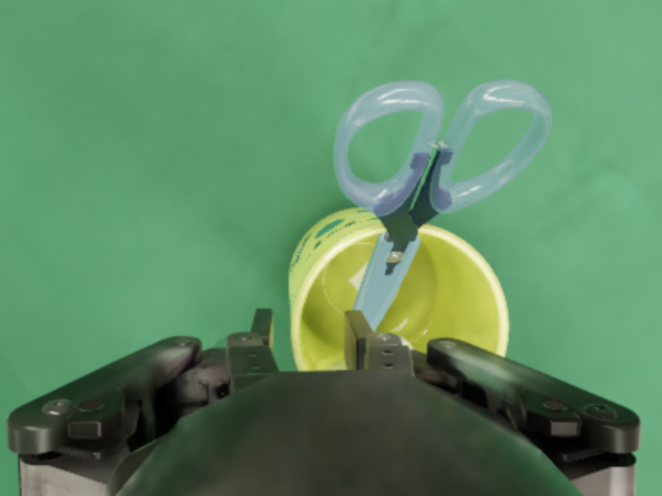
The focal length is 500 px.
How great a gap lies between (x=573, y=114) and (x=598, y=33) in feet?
0.15

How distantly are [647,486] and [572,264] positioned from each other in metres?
0.15

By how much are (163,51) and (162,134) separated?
46mm

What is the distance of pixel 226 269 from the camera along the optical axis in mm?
284

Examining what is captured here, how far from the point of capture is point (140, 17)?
0.26m

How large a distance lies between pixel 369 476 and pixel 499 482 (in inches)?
0.50

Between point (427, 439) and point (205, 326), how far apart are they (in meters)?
0.25

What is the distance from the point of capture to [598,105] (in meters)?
0.29

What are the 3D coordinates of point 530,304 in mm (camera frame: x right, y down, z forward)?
(115, 32, 309)

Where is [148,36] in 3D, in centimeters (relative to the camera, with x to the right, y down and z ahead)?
(-10.2, -11.8, 26.0)

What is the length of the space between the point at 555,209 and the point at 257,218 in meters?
0.17

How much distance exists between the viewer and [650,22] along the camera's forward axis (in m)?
0.29

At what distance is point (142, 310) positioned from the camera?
0.28 m

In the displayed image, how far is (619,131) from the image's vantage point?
29.8 cm

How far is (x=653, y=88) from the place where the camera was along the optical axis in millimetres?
297

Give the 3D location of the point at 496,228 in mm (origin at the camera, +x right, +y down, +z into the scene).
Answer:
(94, -13, 300)

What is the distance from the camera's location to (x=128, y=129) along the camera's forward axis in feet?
0.88

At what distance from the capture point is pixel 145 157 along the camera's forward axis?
271 mm
